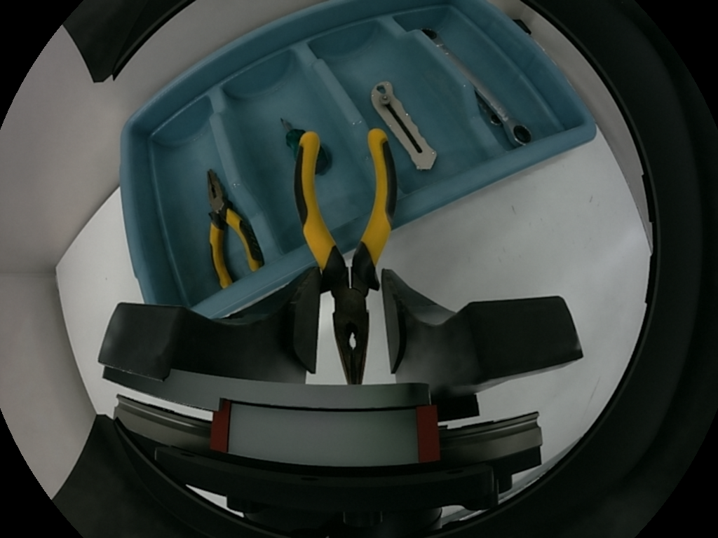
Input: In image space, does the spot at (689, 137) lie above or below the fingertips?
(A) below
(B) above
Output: (B)
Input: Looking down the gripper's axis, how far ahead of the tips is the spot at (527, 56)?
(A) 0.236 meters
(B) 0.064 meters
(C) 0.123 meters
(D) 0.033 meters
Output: (A)
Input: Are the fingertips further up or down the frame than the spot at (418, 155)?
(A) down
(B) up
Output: (A)
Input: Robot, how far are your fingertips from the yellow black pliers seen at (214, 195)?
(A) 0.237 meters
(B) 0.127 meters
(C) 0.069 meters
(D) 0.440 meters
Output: (A)
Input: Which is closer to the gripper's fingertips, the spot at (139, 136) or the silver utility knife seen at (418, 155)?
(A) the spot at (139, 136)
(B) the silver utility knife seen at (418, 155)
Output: (B)
